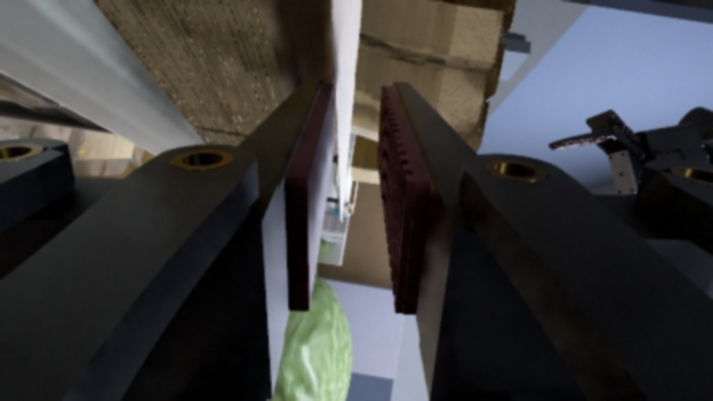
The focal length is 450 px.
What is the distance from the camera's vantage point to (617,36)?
63.58 inches

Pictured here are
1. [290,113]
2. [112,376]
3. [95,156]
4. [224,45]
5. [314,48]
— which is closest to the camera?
[112,376]

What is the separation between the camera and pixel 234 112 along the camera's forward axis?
14.0 cm

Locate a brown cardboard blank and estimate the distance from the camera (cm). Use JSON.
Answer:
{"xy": [492, 88], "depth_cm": 37.4}

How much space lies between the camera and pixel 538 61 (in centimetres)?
187.4

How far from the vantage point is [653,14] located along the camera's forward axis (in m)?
1.47

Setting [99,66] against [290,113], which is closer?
[290,113]

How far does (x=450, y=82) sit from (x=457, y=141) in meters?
0.33

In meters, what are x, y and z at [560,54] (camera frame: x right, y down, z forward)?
(0.821, -0.586, 1.794)

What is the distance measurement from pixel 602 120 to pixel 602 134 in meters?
0.02

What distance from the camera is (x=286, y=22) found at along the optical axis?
11.1 cm

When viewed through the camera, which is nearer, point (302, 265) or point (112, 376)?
point (112, 376)

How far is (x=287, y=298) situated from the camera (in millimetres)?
63

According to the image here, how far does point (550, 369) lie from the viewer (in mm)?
50

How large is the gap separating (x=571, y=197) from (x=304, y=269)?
0.118 feet

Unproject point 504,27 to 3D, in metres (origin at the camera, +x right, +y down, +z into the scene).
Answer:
(0.121, -0.142, 0.365)

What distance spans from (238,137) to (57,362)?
5.77 inches

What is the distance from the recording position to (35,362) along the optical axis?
2.0cm
